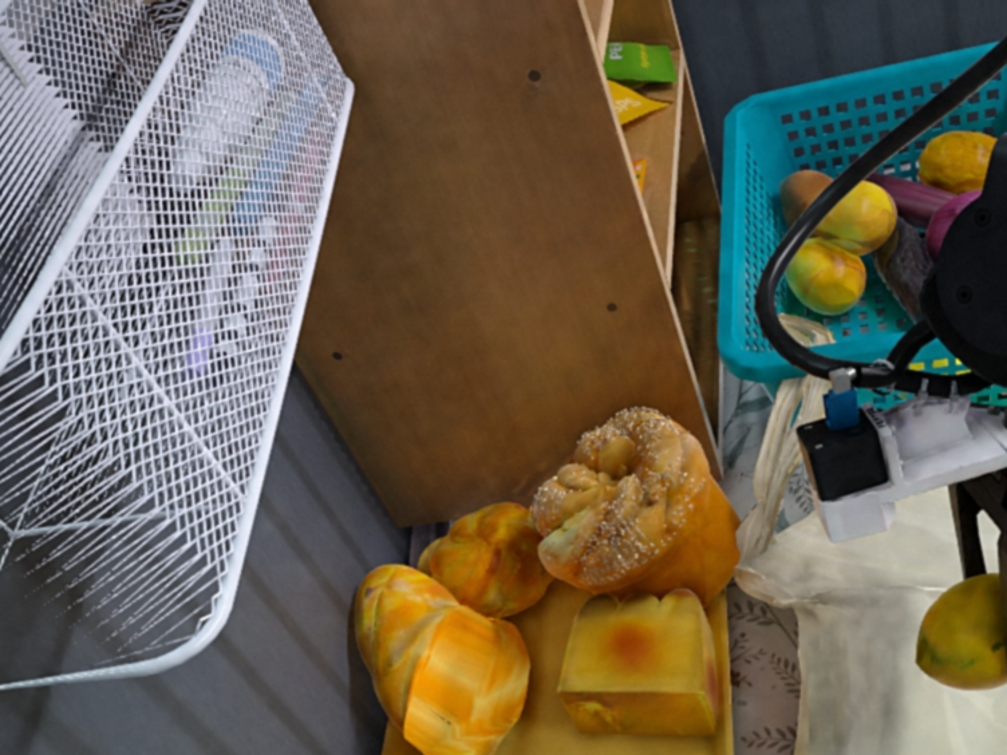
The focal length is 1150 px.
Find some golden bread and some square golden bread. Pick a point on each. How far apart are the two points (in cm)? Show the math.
Golden bread: pixel (470, 696), depth ≈ 70.7 cm
Square golden bread: pixel (603, 675), depth ≈ 66.6 cm
Gap in the image plane ≈ 8.5 cm
Depth gap = 70.7 - 66.6 = 4.1 cm
Distance = √(gap in the image plane² + depth gap²) = √(8.5² + 4.1²) = 9.4 cm
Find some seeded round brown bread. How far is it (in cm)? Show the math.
Position in the image: (683, 530)
Edge pixels: (570, 460), (722, 588)
Size in the image = √((722 - 570)² + (588 - 460)²) = 199 px
Actual size ≈ 12.8 cm
Distance from the camera = focal length · actual size / size in the image = 1150 · 12.8 / 199 = 74.0 cm
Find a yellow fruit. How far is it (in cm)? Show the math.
Position in the image: (967, 659)
Edge pixels: (953, 586), (965, 690)
Size in the image = √((965 - 953)² + (690 - 586)²) = 105 px
Actual size ≈ 4.7 cm
Distance from the camera = focal length · actual size / size in the image = 1150 · 4.7 / 105 = 51.5 cm
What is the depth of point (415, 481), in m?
0.839
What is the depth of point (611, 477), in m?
0.724
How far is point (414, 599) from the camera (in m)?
0.732
